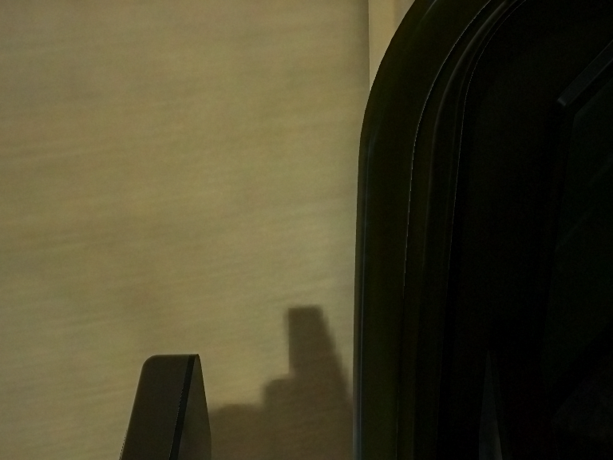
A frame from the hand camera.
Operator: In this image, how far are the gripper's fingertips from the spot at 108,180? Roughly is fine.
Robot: Approximately 8 cm.
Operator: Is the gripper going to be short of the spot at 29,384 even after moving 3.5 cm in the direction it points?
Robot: Yes.
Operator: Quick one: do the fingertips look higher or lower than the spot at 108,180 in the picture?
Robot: Lower.
